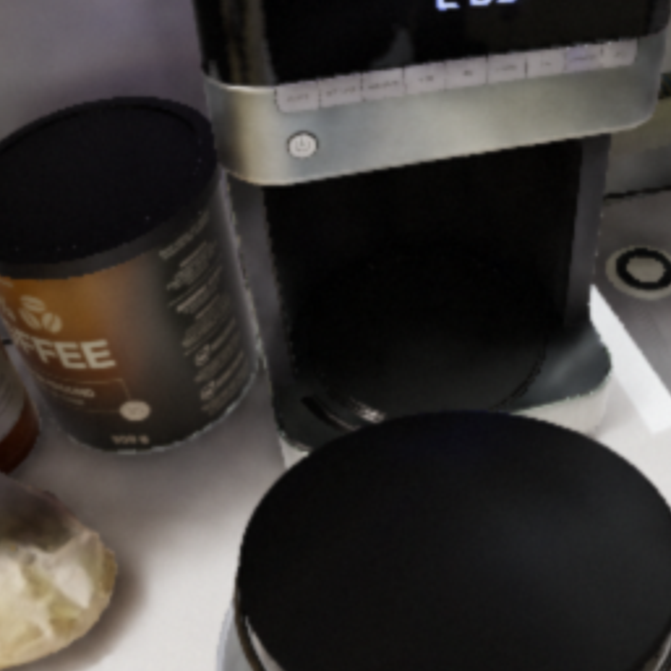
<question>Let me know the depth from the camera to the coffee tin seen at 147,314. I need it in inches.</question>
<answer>About 17.8 inches</answer>
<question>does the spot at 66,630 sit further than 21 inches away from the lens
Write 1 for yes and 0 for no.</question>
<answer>0</answer>
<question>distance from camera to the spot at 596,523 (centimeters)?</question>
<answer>About 20.8 centimeters</answer>
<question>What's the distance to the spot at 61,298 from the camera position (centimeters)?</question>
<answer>About 43.0 centimeters</answer>
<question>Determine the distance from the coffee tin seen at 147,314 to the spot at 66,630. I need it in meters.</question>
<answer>About 0.177 meters</answer>
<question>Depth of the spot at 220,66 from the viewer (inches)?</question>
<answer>About 11.6 inches</answer>
